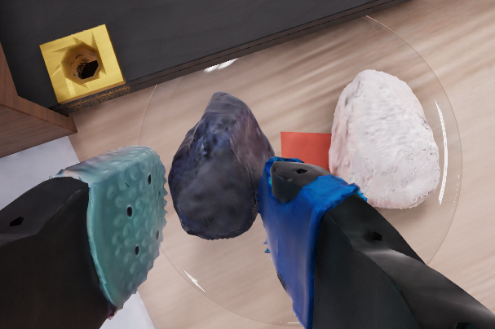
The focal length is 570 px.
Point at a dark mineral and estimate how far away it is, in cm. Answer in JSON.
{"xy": [233, 171], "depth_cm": 11.5}
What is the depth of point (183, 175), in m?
0.117
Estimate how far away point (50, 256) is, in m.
0.084
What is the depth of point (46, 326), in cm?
8.6
